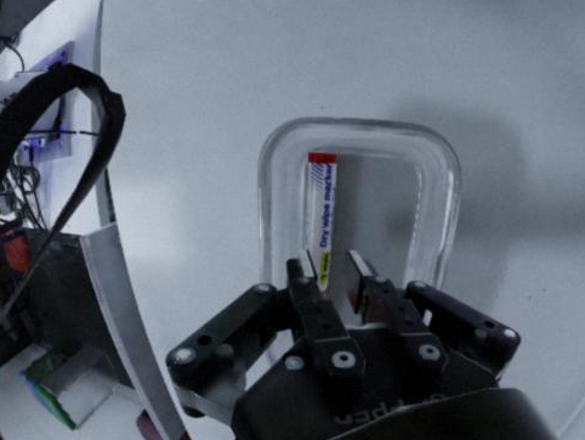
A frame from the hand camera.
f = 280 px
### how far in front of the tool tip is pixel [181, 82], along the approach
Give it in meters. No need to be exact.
About 0.08 m along the axis.

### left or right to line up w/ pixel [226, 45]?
Confirmed: left.

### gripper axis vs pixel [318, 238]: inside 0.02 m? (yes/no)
Yes

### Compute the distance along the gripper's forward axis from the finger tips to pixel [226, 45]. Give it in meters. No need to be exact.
About 0.07 m along the axis.

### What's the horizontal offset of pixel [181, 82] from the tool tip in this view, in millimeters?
Maybe 106 mm left.

